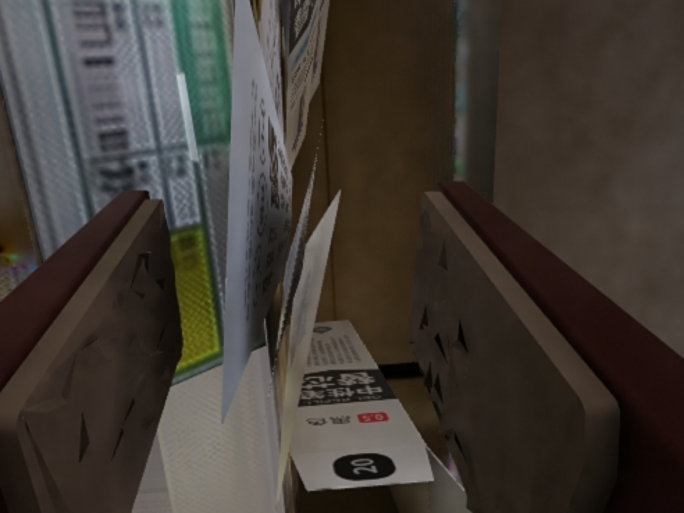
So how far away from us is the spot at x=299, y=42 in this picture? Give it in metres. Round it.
0.18m

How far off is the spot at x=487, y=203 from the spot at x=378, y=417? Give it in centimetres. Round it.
14cm

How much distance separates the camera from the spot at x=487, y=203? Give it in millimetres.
58mm

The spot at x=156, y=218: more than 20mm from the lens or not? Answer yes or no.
yes

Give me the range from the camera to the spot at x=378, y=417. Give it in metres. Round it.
0.19m

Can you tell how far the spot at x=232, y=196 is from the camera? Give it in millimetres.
39mm

